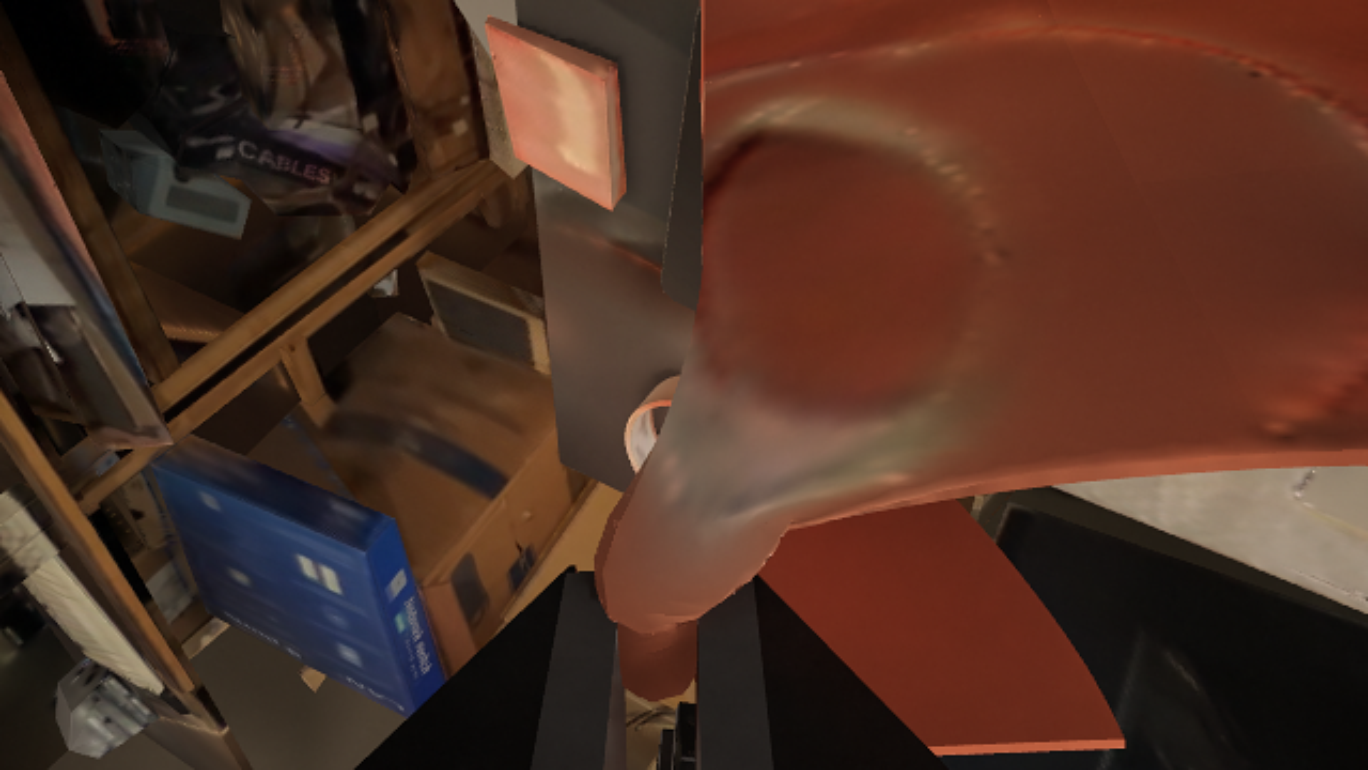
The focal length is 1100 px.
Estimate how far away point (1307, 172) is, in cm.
14.9
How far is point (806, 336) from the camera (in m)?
0.140
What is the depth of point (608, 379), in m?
0.614
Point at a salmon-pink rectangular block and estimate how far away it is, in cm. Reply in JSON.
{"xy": [537, 78], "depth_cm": 47.7}
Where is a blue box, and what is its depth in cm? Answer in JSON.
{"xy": [283, 595], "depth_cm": 138.4}
